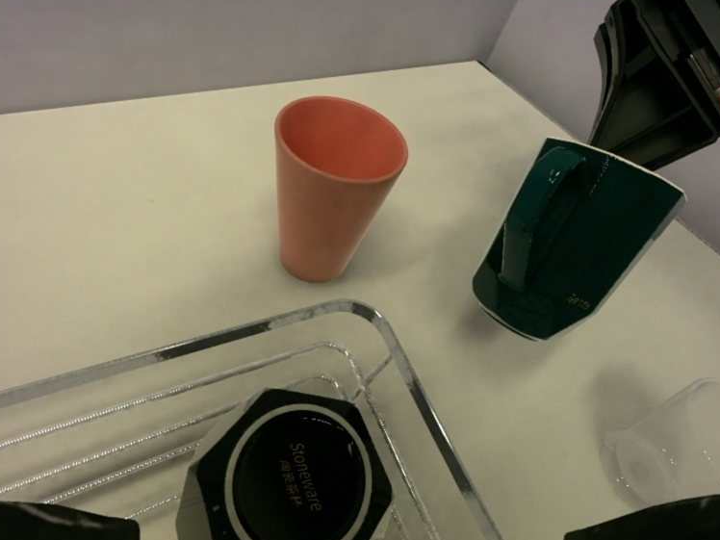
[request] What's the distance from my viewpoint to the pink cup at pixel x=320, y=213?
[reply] The pink cup at pixel x=320, y=213 is at a depth of 10.1 inches.
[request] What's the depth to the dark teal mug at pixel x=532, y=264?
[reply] The depth of the dark teal mug at pixel x=532, y=264 is 8.9 inches.
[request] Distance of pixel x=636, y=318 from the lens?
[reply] Seen from the camera, pixel x=636, y=318 lies at a depth of 16.4 inches.
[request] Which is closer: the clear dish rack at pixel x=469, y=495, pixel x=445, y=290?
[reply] Measured from the camera, the closer of the clear dish rack at pixel x=469, y=495 and pixel x=445, y=290 is the clear dish rack at pixel x=469, y=495.
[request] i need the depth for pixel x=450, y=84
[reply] The camera sees pixel x=450, y=84 at a depth of 24.8 inches.
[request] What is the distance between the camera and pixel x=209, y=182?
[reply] In camera coordinates, pixel x=209, y=182 has a depth of 14.8 inches.
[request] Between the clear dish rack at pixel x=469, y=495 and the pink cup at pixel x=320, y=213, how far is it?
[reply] The pink cup at pixel x=320, y=213 and the clear dish rack at pixel x=469, y=495 are 6.9 inches apart.
